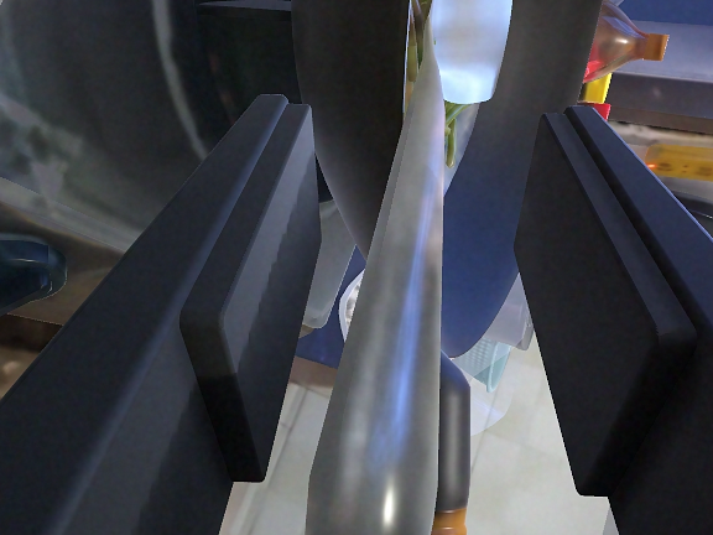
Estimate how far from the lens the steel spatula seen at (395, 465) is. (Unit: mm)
33 mm
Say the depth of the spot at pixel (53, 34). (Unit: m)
0.183 m
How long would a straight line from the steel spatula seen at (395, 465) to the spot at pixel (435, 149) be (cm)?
6.5 cm
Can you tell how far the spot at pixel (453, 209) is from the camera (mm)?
375 mm
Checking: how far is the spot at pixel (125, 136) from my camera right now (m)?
0.216 m
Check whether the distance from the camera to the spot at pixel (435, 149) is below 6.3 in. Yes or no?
Yes
